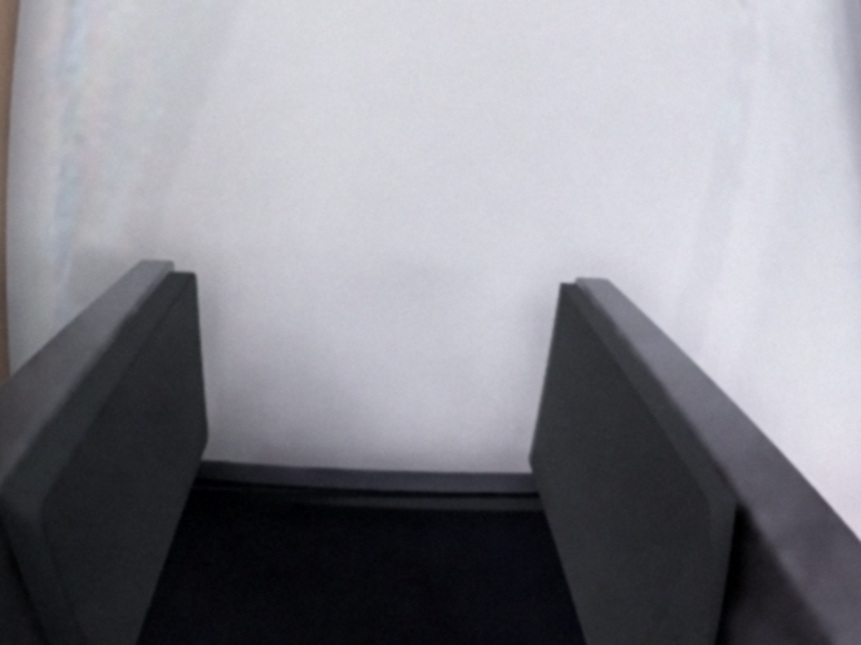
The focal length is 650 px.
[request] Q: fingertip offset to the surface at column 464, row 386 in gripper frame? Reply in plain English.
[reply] 13 millimetres to the right, 8 millimetres down and 9 millimetres forward in the gripper frame.
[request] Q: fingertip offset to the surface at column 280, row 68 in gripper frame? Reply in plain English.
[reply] 13 millimetres to the left, 33 millimetres up and 26 millimetres forward in the gripper frame.
